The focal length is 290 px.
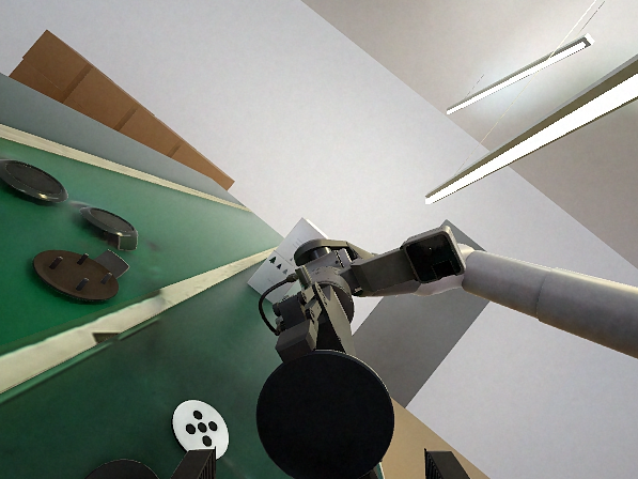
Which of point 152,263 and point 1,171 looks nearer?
point 1,171

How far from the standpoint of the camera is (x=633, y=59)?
0.454m

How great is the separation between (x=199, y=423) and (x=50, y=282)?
20.7 cm

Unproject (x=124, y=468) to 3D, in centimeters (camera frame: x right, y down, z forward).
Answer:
(-13.8, 16.3, 22.0)

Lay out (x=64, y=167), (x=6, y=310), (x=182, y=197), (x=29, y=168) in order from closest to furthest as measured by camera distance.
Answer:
(x=6, y=310), (x=29, y=168), (x=64, y=167), (x=182, y=197)

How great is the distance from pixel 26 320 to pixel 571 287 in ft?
2.076

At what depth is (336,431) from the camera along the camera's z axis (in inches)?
5.46

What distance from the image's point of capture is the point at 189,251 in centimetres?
66.6

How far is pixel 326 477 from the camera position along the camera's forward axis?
0.462ft

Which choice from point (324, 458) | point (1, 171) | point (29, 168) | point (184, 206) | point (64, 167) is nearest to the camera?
point (324, 458)

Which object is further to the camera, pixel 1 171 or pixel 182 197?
pixel 182 197

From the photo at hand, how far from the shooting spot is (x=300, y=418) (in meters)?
0.139

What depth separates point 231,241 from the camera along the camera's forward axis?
3.391 feet

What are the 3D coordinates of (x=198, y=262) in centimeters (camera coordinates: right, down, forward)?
(-26.4, 4.8, 64.8)

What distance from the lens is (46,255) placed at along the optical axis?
0.330 m

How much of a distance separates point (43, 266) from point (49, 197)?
0.161 meters

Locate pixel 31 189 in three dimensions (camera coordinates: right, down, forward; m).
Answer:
(-0.389, -0.069, 0.395)

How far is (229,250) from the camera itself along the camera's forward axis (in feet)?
2.978

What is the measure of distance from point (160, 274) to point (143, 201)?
1.110 feet

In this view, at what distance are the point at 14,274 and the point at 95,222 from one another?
0.544 ft

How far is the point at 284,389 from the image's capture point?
138 mm

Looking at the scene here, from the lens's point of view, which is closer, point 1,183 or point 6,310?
point 6,310

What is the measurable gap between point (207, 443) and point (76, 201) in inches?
17.62
